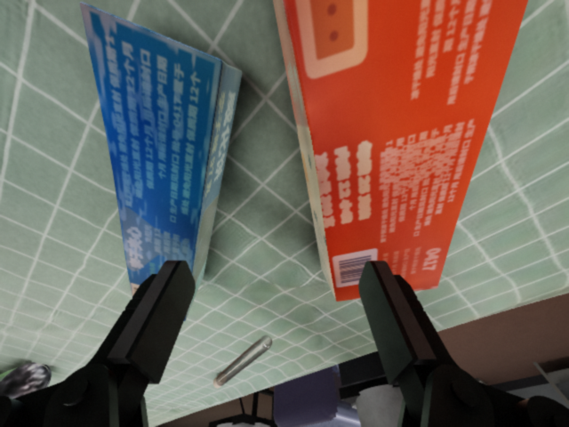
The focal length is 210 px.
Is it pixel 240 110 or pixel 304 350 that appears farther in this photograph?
pixel 304 350

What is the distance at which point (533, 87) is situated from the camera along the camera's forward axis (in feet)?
0.419

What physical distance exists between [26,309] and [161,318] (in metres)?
0.376

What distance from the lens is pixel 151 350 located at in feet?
0.217

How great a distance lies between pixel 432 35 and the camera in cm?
8.0

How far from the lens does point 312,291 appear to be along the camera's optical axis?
0.248 m

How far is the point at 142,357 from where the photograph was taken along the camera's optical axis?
6.2 cm

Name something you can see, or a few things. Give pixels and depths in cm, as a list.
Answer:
- blue cookie box (159, 167): 10.5 cm

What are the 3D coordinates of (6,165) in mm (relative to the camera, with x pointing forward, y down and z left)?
(159, -37, 212)

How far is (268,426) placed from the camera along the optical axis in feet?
2.057

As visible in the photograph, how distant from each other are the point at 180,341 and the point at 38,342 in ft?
0.746

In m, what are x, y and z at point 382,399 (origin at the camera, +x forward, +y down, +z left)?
(0.399, 0.357, -0.188)

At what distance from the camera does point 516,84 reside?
0.415 ft

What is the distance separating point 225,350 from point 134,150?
0.365 metres

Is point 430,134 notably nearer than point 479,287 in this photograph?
Yes

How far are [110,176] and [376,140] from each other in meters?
0.193

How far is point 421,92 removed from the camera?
92mm

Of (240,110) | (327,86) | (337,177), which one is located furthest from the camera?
(240,110)
